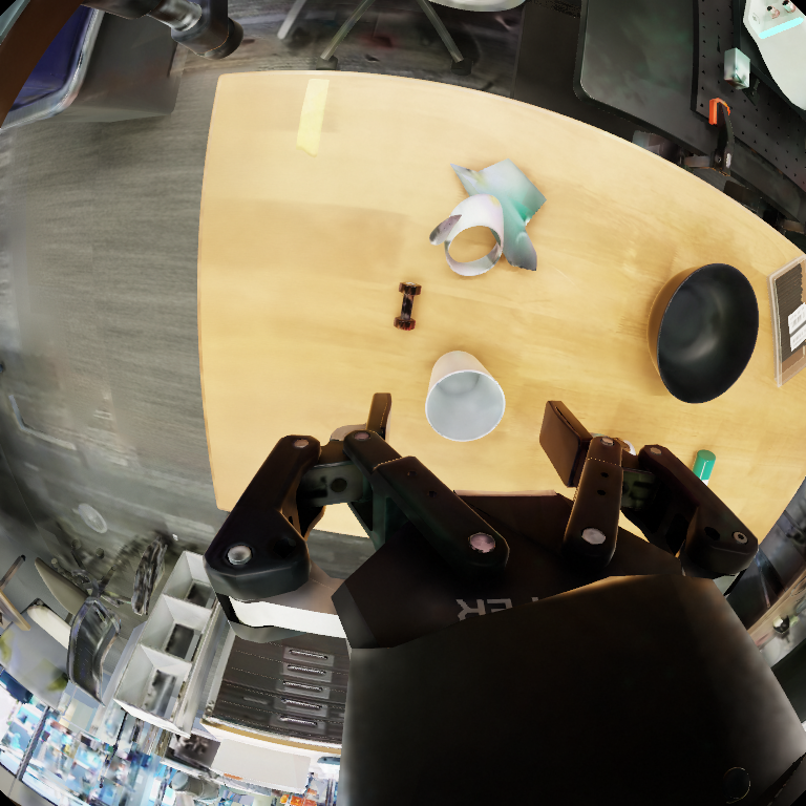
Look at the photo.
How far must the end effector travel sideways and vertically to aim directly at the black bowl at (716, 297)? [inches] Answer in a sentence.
Jog 14.4 in right and 1.9 in up.

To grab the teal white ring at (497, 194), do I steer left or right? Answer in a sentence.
Pretty sure it's right.

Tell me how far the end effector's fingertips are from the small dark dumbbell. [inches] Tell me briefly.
Roughly 9.4 in.

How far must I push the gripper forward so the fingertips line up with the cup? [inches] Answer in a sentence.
The cup is 8.6 in ahead.

